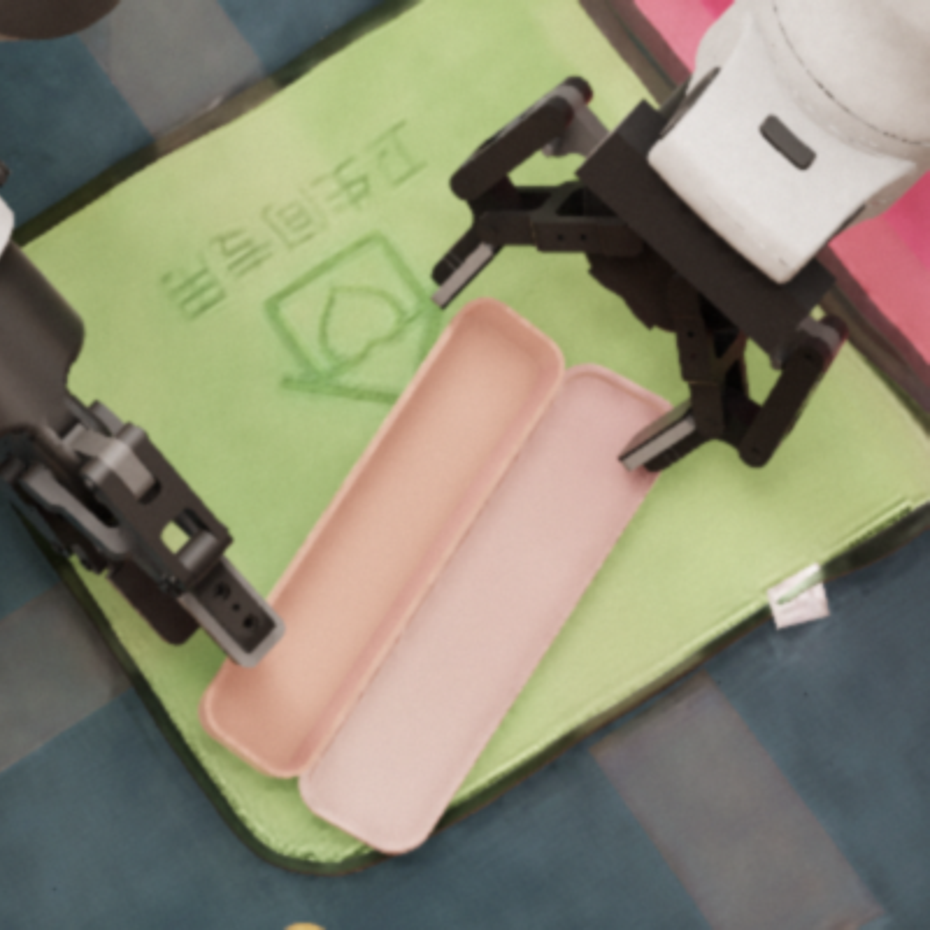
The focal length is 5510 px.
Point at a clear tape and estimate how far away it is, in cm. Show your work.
Location: (656, 756)
Opposite edges: (676, 875), (794, 788)
Size in pixels = √((794 − 676)² + (875 − 788)²) = 147 px
Physical size ≈ 5.3 cm
Depth = focal length × physical size ÷ size in pixels = 5510 × 5.3 ÷ 147 = 198.7 cm
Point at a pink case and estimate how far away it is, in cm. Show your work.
Location: (410, 584)
Opposite edges: (300, 789), (572, 365)
Size in pixels = √((572 − 300)² + (789 − 365)²) = 504 px
Physical size ≈ 19.2 cm
Depth = focal length × physical size ÷ size in pixels = 5510 × 19.2 ÷ 504 = 209.9 cm
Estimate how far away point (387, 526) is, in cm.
201.5
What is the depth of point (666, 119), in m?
1.867
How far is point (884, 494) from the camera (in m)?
2.001
